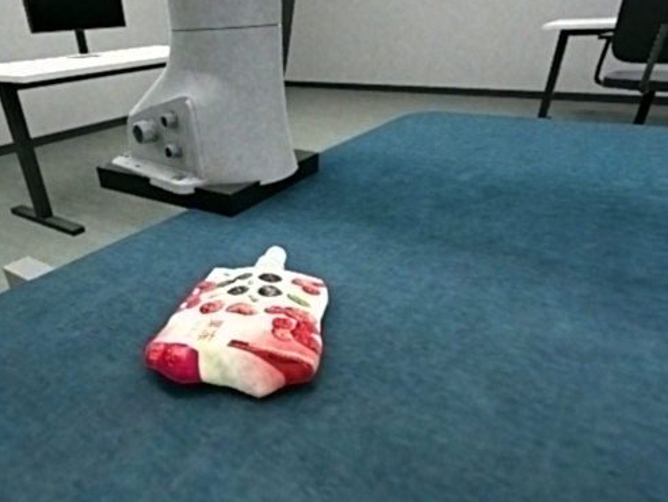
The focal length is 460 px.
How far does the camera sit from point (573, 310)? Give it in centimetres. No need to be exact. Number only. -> 32
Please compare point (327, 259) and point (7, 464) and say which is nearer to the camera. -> point (7, 464)
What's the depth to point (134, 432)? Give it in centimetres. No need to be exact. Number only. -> 20
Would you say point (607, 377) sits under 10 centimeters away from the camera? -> nope
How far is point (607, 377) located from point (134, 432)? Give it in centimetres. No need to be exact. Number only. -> 24
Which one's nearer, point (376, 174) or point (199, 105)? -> point (199, 105)
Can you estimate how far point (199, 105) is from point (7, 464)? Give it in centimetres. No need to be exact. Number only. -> 35
